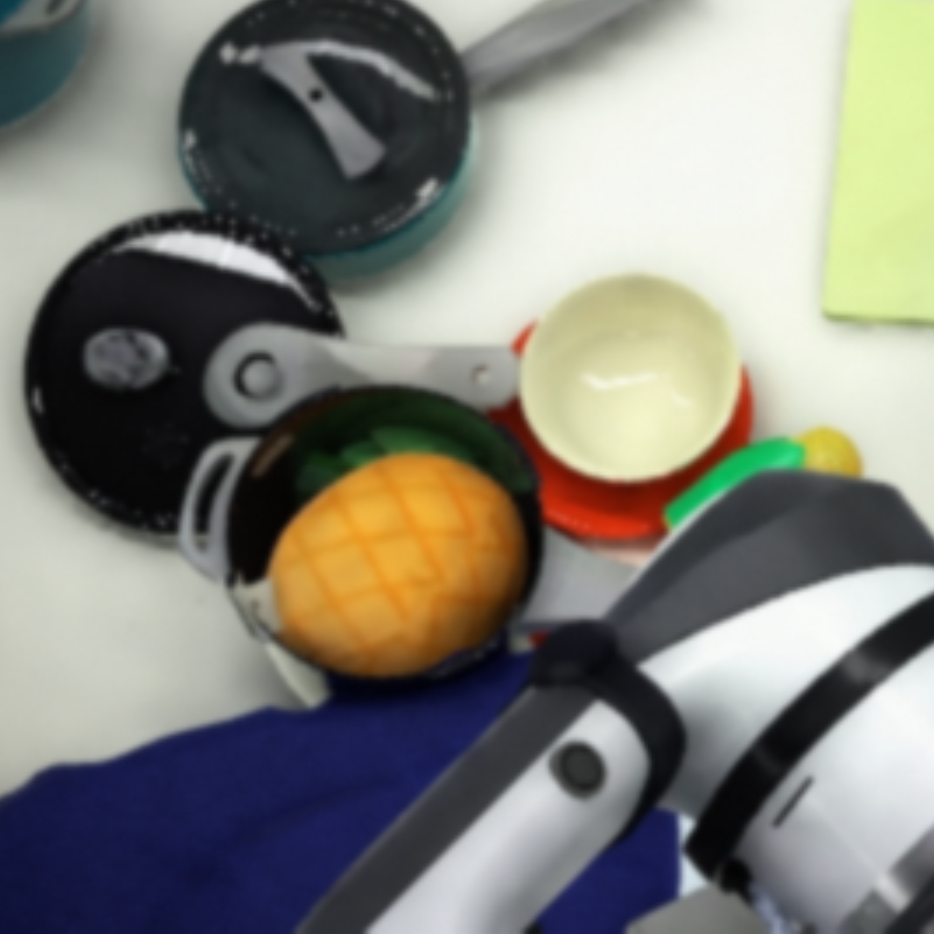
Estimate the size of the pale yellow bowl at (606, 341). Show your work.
True span ≈ 8.1 cm
Edge pixels: (522, 377), (740, 377)
Apparent span = 740 − 522 = 218 px
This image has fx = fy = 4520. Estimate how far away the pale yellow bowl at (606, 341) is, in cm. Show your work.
Distance = focal length × true span ÷ apparent span = 4520 × 8.1 ÷ 218 = 167.9 cm
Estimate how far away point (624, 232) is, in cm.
173.1
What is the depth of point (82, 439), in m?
1.683
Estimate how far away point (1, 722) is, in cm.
166.7
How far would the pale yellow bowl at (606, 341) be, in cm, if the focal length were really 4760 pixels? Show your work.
Distance = focal length × true span ÷ apparent span = 4760 × 8.1 ÷ 218 = 176.9 cm
